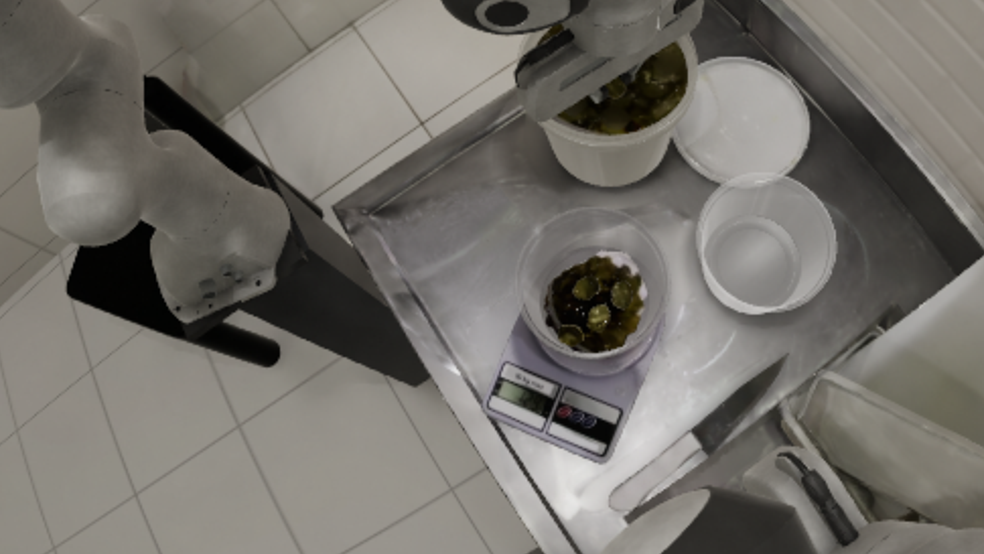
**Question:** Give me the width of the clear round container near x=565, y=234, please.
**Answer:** around 6.1 inches

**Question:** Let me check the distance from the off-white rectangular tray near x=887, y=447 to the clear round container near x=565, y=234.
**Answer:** around 19.7 inches

